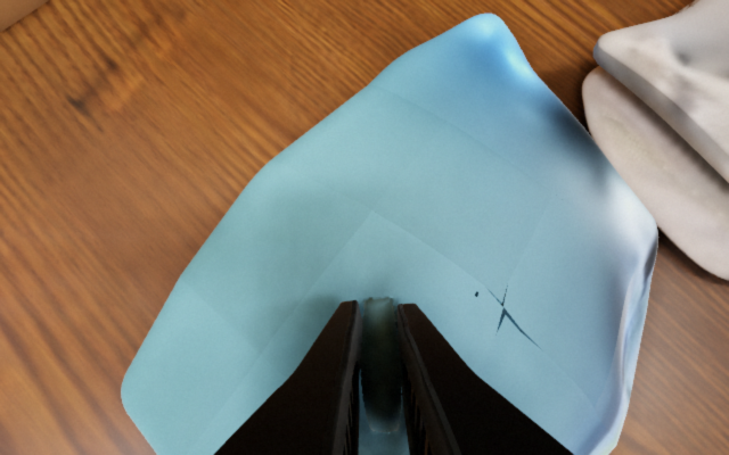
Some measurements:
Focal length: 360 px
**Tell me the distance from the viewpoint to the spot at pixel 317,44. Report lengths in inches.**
The depth is 7.8 in.

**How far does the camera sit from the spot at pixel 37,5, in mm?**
Roughly 202 mm.

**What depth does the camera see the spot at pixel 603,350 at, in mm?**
It's roughly 123 mm from the lens.

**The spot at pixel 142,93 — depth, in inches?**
7.6 in, roughly.

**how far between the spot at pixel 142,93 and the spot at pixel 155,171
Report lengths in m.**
About 0.045 m.

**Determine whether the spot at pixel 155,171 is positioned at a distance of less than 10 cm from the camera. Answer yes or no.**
no

